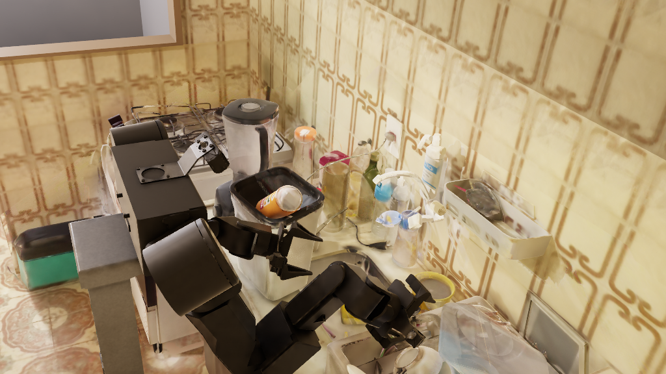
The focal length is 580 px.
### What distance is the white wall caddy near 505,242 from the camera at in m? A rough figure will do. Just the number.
1.3

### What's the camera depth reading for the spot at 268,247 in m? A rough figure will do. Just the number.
1.3

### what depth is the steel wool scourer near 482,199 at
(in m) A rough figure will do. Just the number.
1.4

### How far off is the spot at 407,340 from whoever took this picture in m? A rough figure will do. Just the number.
1.1

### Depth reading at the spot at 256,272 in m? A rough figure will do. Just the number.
1.6

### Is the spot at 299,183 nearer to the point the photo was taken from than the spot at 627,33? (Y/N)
N

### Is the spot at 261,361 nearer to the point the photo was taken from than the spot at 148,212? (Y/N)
N

